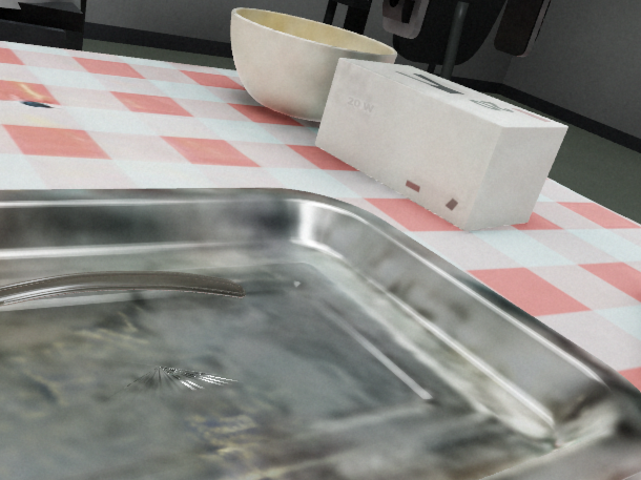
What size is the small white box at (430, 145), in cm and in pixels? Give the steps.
Actual size ~ 13.2 cm
Opposite edges: (325, 105), (542, 188)
Apparent size = sqrt((542 - 325)**2 + (188 - 105)**2) = 232 px
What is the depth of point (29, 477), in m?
0.150
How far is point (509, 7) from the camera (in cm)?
41.1
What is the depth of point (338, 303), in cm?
25.3
